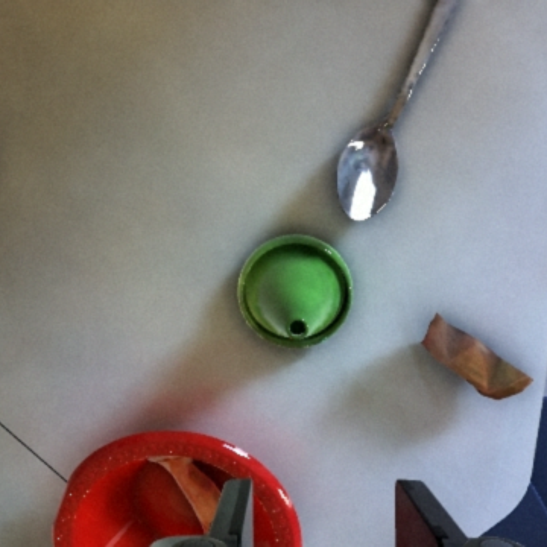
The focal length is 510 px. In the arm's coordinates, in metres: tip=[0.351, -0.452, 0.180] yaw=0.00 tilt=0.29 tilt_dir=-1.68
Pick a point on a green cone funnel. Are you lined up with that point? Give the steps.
Green cone funnel: at (280, 271)
Where the gripper would land: (310, 334)
Offset right in the picture ~ -0.017 m
Offset up in the picture ~ 0.029 m
Picture right, in the arm's axes = (cos(yaw), sin(yaw)) = (cos(0.00), sin(0.00)) = (1.000, 0.000)
Picture up, in the arm's axes = (-sin(yaw), cos(yaw)) = (0.000, 1.000)
Move = offset right * picture right + offset up * picture up = -0.017 * (1.000, 0.000) + 0.029 * (0.000, 1.000) = (-0.017, 0.029) m
Goal = tip + move = (0.351, -0.452) + (-0.017, 0.029) = (0.334, -0.423) m
Length of the move = sqrt((-0.017)**2 + 0.029**2) = 0.034 m
Lined up (within 0.02 m)? 0.034 >= 0.02, so no
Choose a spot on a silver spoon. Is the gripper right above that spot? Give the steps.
Silver spoon: at (373, 173)
Where the gripper would land: (310, 334)
Offset right in the picture ~ 0.035 m
Offset up in the picture ~ 0.082 m
Picture right, in the arm's axes = (cos(yaw), sin(yaw)) = (cos(0.00), sin(0.00)) = (1.000, 0.000)
Picture up, in the arm's axes = (-sin(yaw), cos(yaw)) = (0.000, 1.000)
Move = offset right * picture right + offset up * picture up = 0.035 * (1.000, 0.000) + 0.082 * (0.000, 1.000) = (0.035, 0.082) m
Goal = tip + move = (0.351, -0.452) + (0.035, 0.082) = (0.386, -0.370) m
Length of the move = sqrt(0.035**2 + 0.082**2) = 0.089 m
Lined up (within 0.02 m)? 0.089 >= 0.02, so no
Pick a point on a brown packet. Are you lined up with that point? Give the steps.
Brown packet: at (470, 365)
Where the gripper would land: (310, 334)
Offset right in the picture ~ 0.095 m
Offset up in the picture ~ -0.028 m
Picture right, in the arm's axes = (cos(yaw), sin(yaw)) = (cos(0.00), sin(0.00)) = (1.000, 0.000)
Picture up, in the arm's axes = (-sin(yaw), cos(yaw)) = (0.000, 1.000)
Move = offset right * picture right + offset up * picture up = 0.095 * (1.000, 0.000) + (-0.028) * (0.000, 1.000) = (0.095, -0.028) m
Goal = tip + move = (0.351, -0.452) + (0.095, -0.028) = (0.446, -0.480) m
Length of the move = sqrt(0.095**2 + (-0.028)**2) = 0.099 m
Lined up (within 0.02 m)? 0.099 >= 0.02, so no
